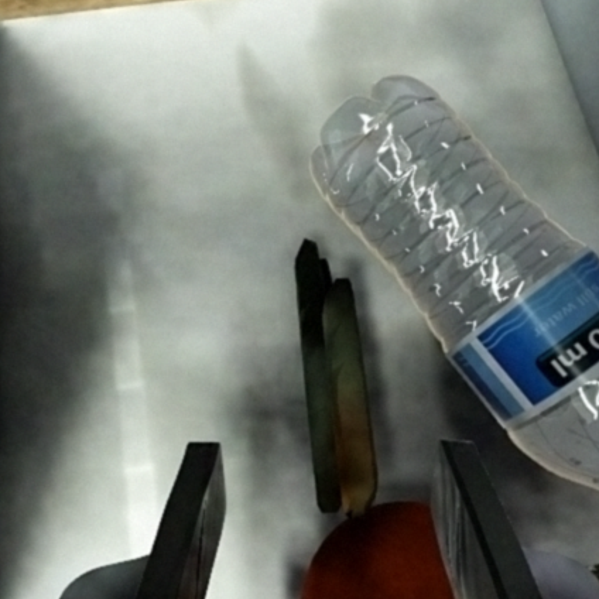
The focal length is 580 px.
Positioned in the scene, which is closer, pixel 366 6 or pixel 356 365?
pixel 356 365

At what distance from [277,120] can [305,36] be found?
0.176ft

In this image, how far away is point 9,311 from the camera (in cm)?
25.1

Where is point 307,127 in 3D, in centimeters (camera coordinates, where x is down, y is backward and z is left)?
(-8.4, -27.9, -0.4)

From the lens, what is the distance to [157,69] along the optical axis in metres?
0.289

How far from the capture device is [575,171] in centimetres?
27.2

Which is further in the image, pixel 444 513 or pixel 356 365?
pixel 356 365

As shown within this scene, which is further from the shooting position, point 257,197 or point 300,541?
point 257,197

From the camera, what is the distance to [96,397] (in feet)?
0.786

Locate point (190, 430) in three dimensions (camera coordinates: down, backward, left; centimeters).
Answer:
(5.3, -23.6, 4.4)

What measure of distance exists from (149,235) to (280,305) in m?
0.069

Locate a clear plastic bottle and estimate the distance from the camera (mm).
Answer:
(479, 260), 196 mm

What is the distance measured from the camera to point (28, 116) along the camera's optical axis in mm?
280

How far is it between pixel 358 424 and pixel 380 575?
43 millimetres

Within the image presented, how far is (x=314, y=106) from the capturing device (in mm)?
282

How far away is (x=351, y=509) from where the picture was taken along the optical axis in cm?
17.8

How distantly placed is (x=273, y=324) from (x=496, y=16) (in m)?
0.204

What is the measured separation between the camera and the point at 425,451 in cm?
23.3
